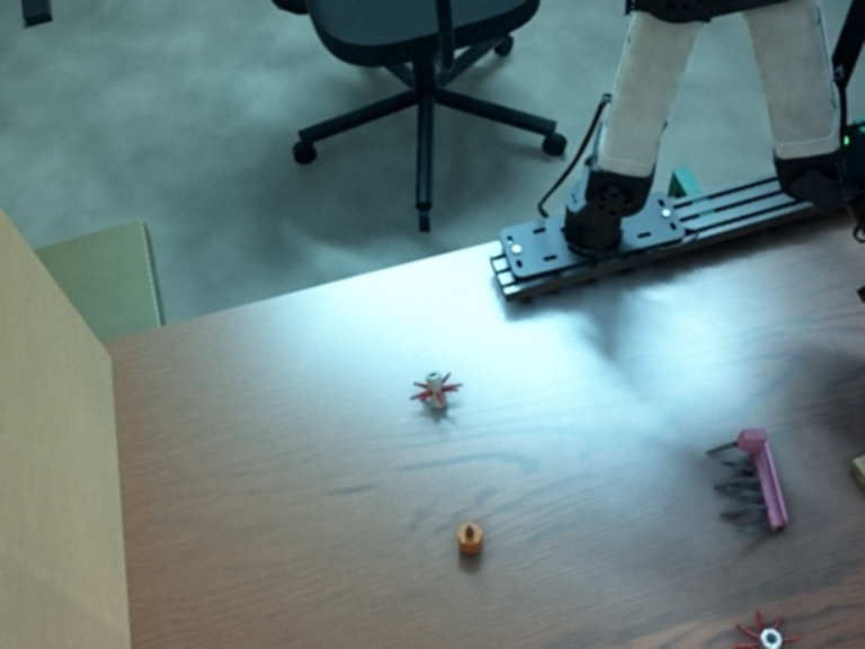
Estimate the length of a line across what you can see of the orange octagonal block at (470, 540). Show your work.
Physical size: about 3.3 cm
Endpoints: (467, 521), (473, 554)
Size in pixels = sqrt((473 - 467)^2 + (554 - 521)^2) = 34 px
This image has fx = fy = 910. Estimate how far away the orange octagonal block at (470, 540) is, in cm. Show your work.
Depth = focal length * physical size / size in pixels = 910 * 3.3 / 34 = 88.3 cm
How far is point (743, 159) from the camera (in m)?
2.09
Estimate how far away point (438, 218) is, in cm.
206.6
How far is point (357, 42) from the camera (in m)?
1.69
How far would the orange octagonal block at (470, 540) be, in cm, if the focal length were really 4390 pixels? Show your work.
Depth = focal length * physical size / size in pixels = 4390 * 3.3 / 34 = 426.1 cm
